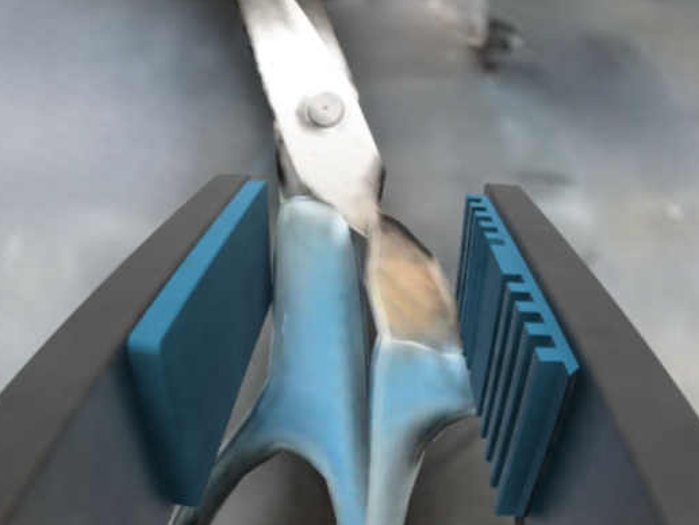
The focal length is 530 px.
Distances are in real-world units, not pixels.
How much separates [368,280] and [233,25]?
0.074 m

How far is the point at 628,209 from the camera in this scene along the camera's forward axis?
11.1cm

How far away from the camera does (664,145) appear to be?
0.365ft

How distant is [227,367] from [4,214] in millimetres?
82

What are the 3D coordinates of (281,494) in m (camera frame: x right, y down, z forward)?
(-0.014, 0.048, 0.104)

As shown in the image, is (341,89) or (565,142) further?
(565,142)

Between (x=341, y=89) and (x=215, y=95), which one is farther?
(x=215, y=95)

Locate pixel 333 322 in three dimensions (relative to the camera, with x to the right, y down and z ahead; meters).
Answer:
(-0.003, 0.010, 0.084)

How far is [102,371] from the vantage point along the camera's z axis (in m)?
0.037

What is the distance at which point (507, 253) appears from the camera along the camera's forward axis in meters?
0.060

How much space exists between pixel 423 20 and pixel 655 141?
0.203ft

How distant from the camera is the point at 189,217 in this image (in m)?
0.065

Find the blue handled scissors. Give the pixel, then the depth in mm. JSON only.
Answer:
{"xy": [312, 92], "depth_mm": 92}

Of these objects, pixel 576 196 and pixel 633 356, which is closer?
pixel 633 356

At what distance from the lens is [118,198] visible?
0.110m

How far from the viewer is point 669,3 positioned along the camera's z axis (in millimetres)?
112

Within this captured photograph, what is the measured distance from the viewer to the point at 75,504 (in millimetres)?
31

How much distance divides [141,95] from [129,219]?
0.098 ft
